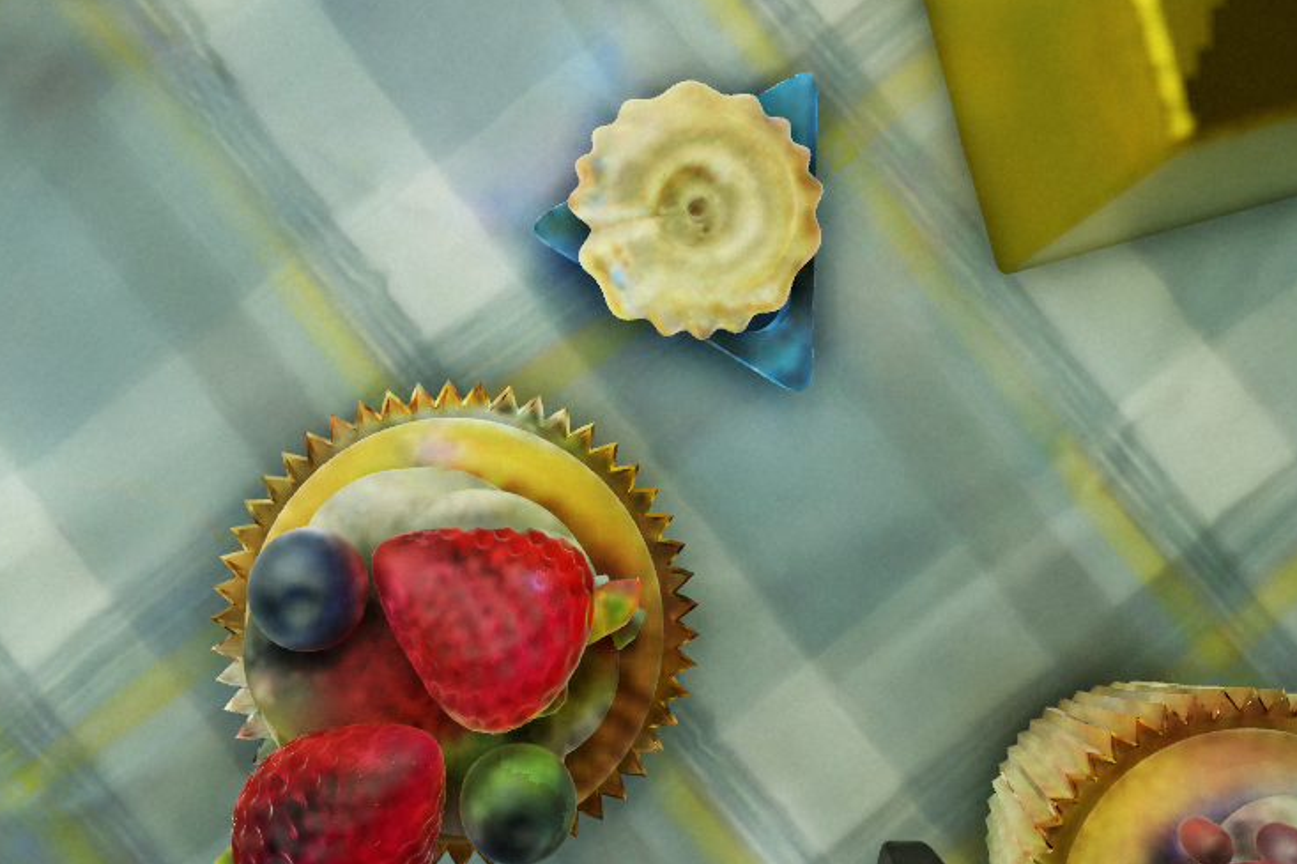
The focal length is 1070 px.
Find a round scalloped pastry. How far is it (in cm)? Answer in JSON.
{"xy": [694, 153], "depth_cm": 17.0}
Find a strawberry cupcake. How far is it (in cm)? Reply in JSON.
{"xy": [510, 611], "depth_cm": 12.0}
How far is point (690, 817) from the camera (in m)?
0.185
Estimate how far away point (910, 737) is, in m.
0.186
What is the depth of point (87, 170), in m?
0.185
